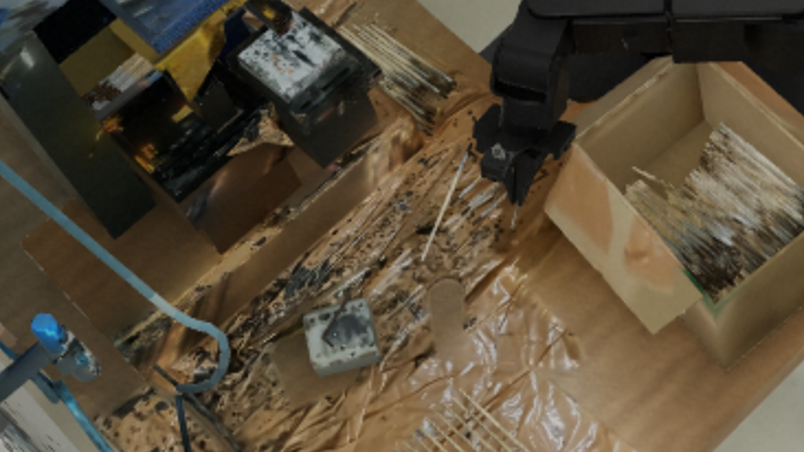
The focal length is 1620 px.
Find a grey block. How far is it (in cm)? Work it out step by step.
Pixel: (348, 330)
Edge pixels: (307, 345), (375, 329)
Apparent size = sqrt((375 - 307)^2 + (345 - 329)^2) = 70 px
Actual size: about 8.6 cm
Depth = focal length * actual size / apparent size = 1620 * 8.6 / 70 = 199.0 cm
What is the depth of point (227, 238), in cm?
200.4
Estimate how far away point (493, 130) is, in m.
1.78
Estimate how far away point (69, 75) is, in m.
1.85
